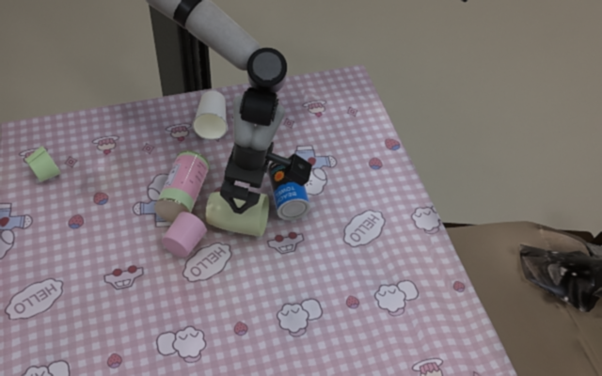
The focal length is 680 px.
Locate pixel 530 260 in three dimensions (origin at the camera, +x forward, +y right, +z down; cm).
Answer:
(158.2, 53.6, 17.0)

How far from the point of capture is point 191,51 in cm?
181.9

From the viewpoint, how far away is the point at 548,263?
1575mm

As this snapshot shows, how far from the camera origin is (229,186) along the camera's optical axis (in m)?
1.15

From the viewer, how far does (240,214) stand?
1258mm

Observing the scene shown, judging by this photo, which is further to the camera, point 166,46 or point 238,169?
point 166,46

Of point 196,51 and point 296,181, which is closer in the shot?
point 296,181

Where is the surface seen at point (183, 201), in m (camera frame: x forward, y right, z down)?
(1.279, -0.221, 0.026)

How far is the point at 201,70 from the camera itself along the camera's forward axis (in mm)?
1904

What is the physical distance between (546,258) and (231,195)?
2.719ft

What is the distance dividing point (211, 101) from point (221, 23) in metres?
0.39

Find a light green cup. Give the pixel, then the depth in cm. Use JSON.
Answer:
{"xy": [39, 166], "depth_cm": 133.2}

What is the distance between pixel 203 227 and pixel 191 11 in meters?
0.40

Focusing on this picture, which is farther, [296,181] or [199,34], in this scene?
[296,181]

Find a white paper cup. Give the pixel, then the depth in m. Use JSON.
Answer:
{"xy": [210, 126], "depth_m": 1.489}

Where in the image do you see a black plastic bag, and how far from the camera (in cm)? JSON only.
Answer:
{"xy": [578, 287], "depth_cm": 152.9}

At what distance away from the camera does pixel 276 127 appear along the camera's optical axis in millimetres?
1119

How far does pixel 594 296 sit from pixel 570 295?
54 mm

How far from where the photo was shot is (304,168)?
117.3 centimetres

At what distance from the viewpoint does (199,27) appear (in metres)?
1.08
